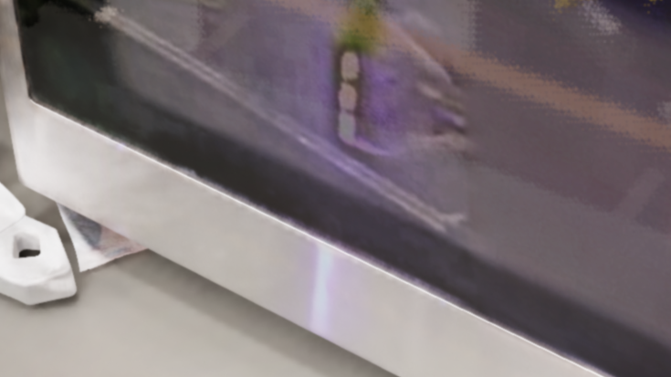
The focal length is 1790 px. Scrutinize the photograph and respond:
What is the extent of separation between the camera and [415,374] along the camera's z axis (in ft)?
2.415

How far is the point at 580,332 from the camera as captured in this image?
66.2cm

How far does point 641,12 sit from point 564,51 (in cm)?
3.7

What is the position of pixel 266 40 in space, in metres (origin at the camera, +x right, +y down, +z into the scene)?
(-0.026, -0.056, 0.676)

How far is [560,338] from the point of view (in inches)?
26.38

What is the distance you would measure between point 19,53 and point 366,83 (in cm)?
19.3

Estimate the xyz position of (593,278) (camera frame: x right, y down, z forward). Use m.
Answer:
(0.093, 0.032, 0.641)

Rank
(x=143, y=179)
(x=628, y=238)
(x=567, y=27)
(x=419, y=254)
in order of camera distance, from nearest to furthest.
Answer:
(x=567, y=27)
(x=628, y=238)
(x=419, y=254)
(x=143, y=179)

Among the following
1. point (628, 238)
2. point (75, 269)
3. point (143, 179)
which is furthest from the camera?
point (75, 269)

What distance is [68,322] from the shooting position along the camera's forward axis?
80.8 centimetres

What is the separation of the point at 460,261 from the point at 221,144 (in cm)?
11.6

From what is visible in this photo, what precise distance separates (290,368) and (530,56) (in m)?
0.239

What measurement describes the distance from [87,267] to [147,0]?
17.1 centimetres

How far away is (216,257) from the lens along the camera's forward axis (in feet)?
2.545

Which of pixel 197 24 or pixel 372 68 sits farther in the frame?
pixel 197 24

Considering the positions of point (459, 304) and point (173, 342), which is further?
point (173, 342)

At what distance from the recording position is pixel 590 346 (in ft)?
2.174

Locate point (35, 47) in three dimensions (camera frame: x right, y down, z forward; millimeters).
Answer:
(-129, -60, 772)

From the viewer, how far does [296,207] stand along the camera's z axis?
72.4 centimetres

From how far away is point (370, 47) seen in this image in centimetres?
64.4

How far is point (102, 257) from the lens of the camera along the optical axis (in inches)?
32.83

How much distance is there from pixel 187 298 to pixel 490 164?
0.225 m

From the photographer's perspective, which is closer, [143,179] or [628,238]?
[628,238]
